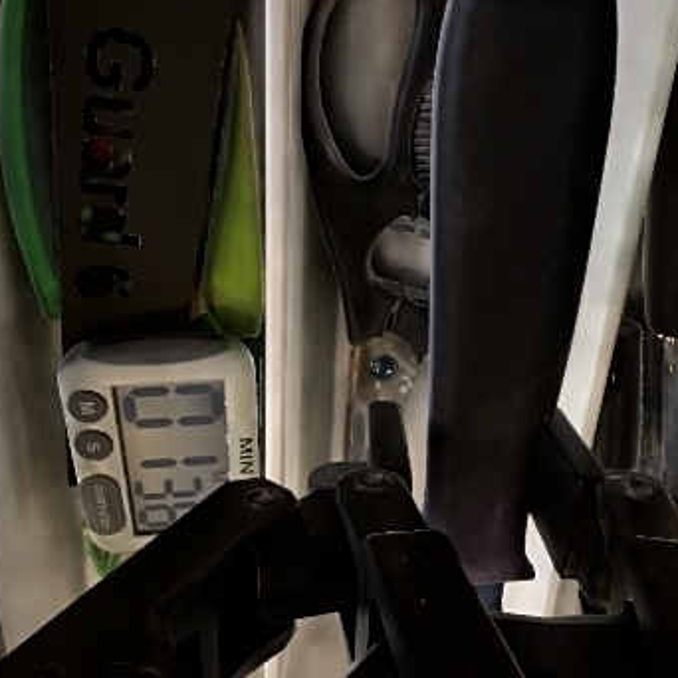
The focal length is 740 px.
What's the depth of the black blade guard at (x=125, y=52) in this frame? about 20.0 cm
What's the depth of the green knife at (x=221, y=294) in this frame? about 23.9 cm
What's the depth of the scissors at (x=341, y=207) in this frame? about 22.4 cm
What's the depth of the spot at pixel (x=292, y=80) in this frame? about 18.8 cm
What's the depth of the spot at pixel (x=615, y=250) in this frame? about 19.7 cm
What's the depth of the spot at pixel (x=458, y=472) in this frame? about 15.8 cm
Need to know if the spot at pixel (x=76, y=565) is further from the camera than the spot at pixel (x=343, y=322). yep
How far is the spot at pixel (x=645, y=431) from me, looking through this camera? about 25.9 cm
